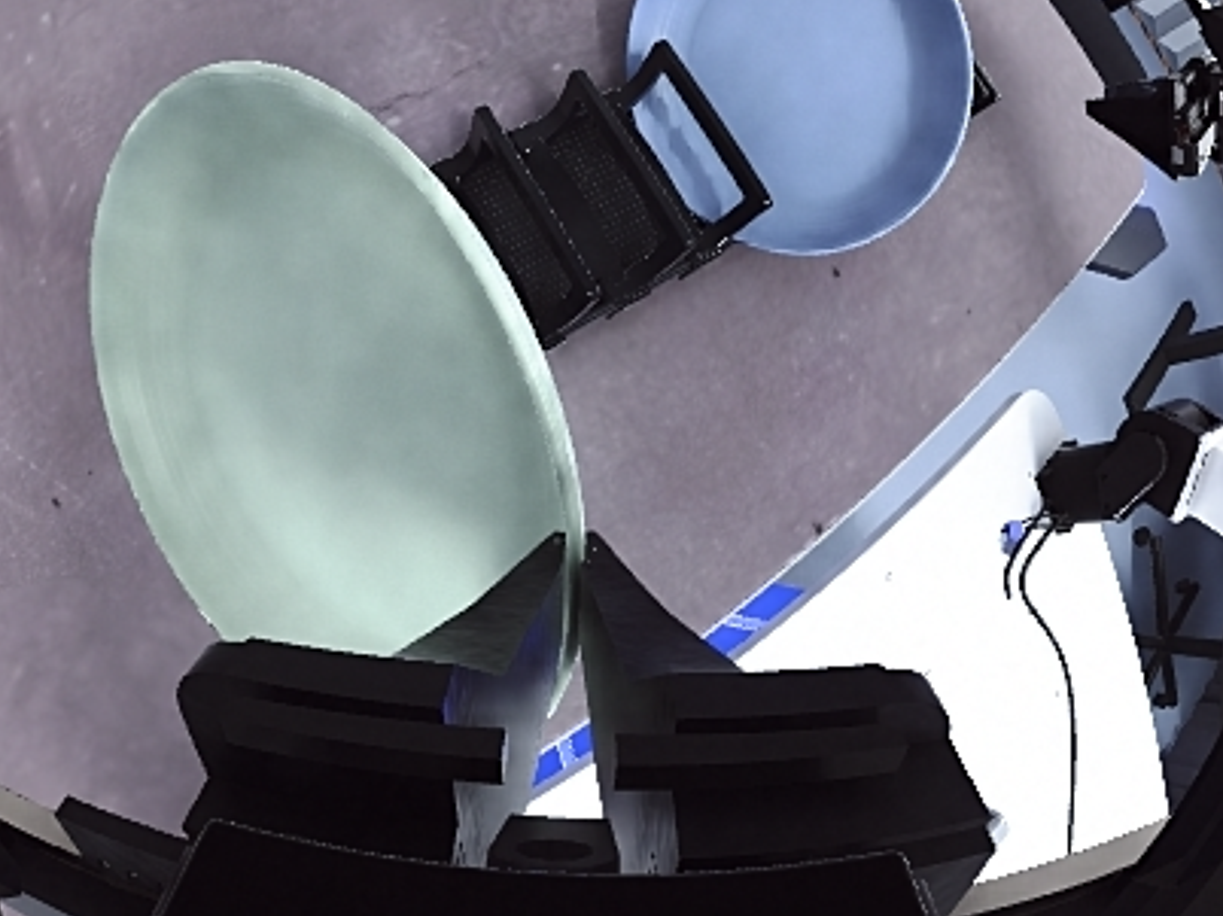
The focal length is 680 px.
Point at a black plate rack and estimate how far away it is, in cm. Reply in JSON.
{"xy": [591, 211], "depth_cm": 35.9}
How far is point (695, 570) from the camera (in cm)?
36.1
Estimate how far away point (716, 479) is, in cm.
37.3
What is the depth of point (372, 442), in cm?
17.1
